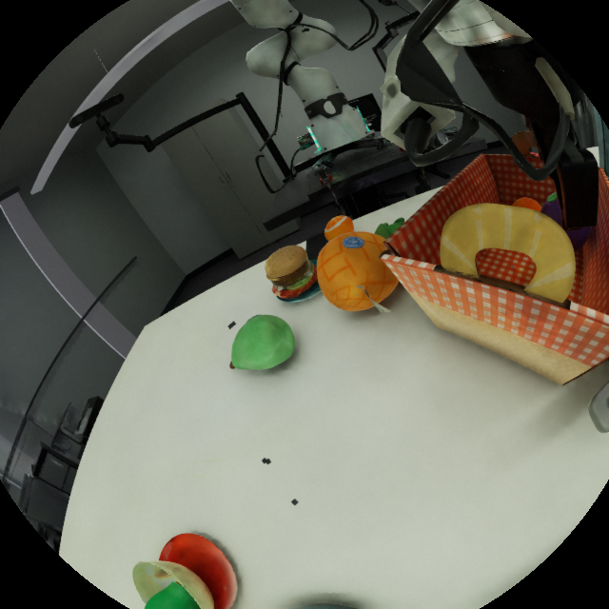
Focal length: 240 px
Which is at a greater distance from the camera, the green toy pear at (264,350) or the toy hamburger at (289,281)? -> toy hamburger
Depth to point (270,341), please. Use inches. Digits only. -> 9.4
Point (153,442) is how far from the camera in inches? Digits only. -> 10.6
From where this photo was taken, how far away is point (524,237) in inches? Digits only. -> 3.1
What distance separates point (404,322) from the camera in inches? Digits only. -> 9.3
